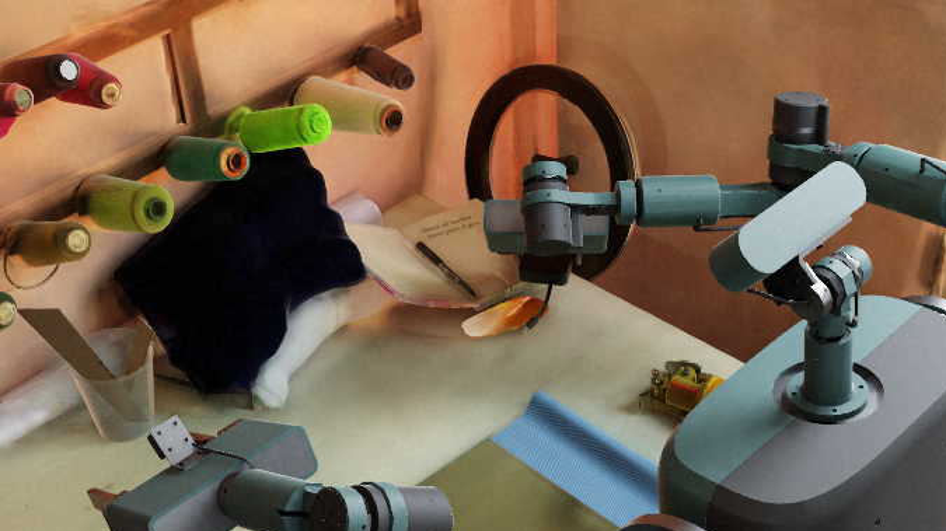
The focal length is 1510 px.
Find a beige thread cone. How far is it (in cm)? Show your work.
Position in the image: (344, 104)
Endpoints: (343, 132), (355, 87)
Apparent span = sqrt((355 - 343)**2 + (132 - 87)**2) = 47 px
Real span ~ 6.0 cm
Distance = focal length * real span / apparent span = 1510 * 6.0 / 47 = 192.8 cm
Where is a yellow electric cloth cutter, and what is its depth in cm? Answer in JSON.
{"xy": [686, 381], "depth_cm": 182.5}
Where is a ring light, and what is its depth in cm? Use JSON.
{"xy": [615, 128], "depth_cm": 200.4}
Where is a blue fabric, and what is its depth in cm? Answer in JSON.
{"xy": [606, 467], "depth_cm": 176.6}
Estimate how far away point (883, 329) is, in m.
1.32
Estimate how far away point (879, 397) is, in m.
1.26
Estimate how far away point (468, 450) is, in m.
1.79
